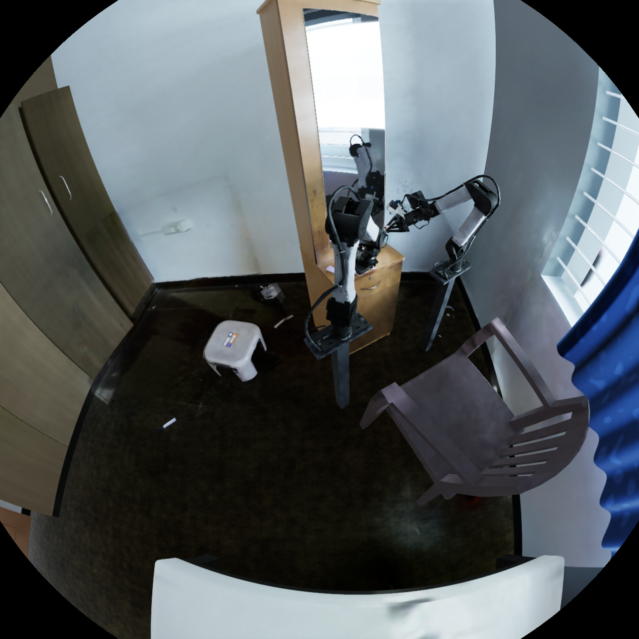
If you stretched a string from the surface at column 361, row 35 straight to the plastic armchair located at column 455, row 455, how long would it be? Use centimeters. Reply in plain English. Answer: Going straight from the surface at column 361, row 35 to the plastic armchair located at column 455, row 455 covers 136.1 cm.
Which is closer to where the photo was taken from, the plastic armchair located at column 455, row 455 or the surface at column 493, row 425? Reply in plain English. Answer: When the plastic armchair located at column 455, row 455 and the surface at column 493, row 425 are compared by distance to the camera, the closer is the plastic armchair located at column 455, row 455.
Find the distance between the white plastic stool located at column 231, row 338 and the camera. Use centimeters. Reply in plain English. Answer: Looking through the camera, the white plastic stool located at column 231, row 338 is about 149.0 cm away.
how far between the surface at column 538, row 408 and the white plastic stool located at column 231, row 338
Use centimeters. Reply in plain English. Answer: Taking depth into account, the surface at column 538, row 408 and the white plastic stool located at column 231, row 338 are 155.6 cm apart.
